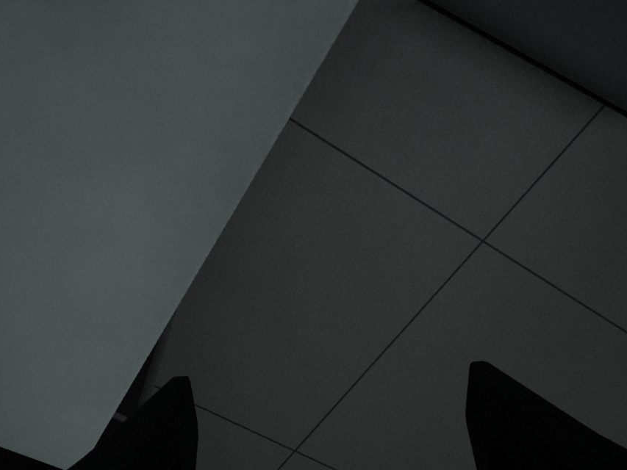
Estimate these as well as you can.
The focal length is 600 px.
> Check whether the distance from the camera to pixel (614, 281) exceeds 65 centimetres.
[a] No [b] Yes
[b] Yes
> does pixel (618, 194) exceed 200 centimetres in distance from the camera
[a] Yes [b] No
[b] No
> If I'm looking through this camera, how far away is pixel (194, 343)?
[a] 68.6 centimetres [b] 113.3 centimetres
[b] 113.3 centimetres
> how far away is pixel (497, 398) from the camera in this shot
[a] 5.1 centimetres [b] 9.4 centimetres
[b] 9.4 centimetres
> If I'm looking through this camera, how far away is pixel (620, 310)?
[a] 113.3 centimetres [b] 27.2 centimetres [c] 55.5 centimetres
[a] 113.3 centimetres
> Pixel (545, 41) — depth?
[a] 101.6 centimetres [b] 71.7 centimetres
[b] 71.7 centimetres
